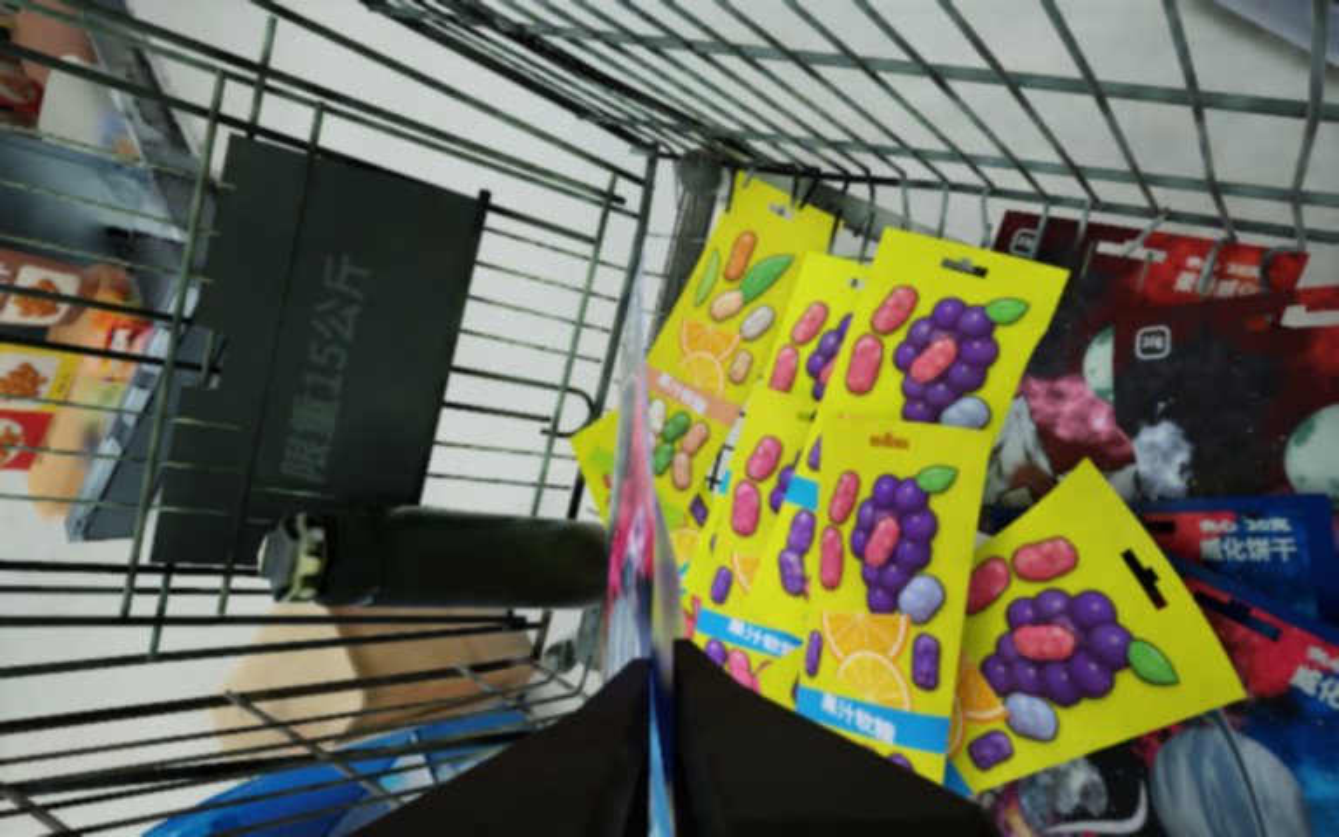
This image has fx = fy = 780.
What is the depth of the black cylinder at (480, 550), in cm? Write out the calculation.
Physical span ~ 6.6 cm
Edges: (480, 608), (481, 511)
Span in the image = sqrt((481 - 480)**2 + (608 - 511)**2) = 97 px
Depth = focal length * physical span / span in the image = 780 * 6.6 / 97 = 53.1 cm
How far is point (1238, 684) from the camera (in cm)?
27.1
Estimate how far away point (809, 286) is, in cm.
48.1
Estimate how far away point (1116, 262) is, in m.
0.37
